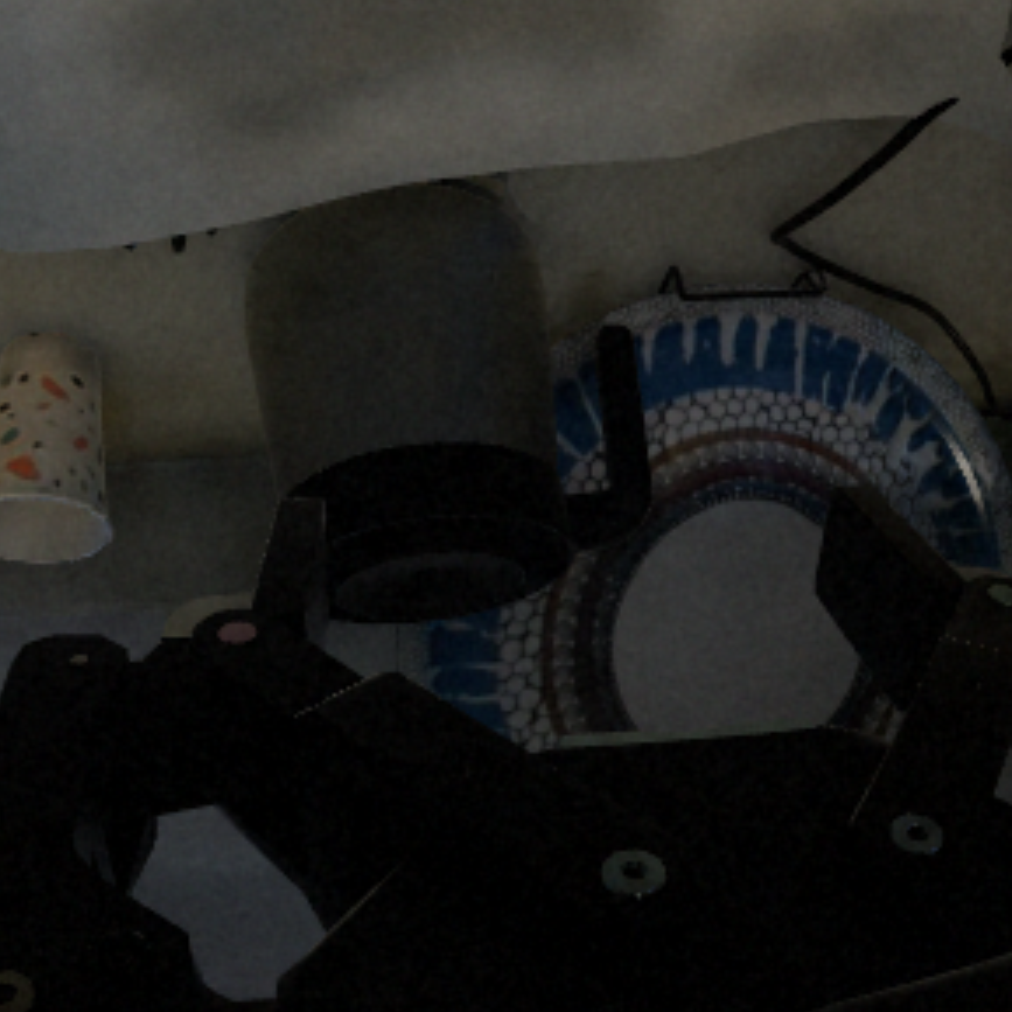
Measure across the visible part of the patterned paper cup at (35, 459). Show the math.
Actual size ≈ 13.1 cm
Opposite edges: (35, 332), (35, 562)
Size in the image = 562 − 332 = 230 px
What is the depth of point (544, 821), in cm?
7.7
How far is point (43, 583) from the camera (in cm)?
62.5
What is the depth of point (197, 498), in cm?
66.5
